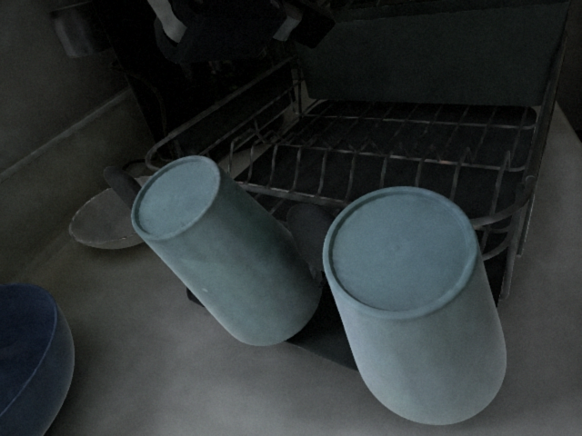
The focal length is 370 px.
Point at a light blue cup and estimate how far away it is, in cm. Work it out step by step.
Location: (416, 241)
Edges: (343, 326), (490, 286)
Size in pixels = √((490 - 343)² + (326 - 286)²) = 152 px
Actual size ≈ 5.8 cm
Distance from the camera = focal length × actual size / size in pixels = 370 × 5.8 / 152 = 14.1 cm
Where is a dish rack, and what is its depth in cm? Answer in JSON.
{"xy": [303, 220], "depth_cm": 21.0}
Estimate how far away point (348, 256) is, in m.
0.143
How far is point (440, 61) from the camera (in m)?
0.434
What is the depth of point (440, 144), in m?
0.447
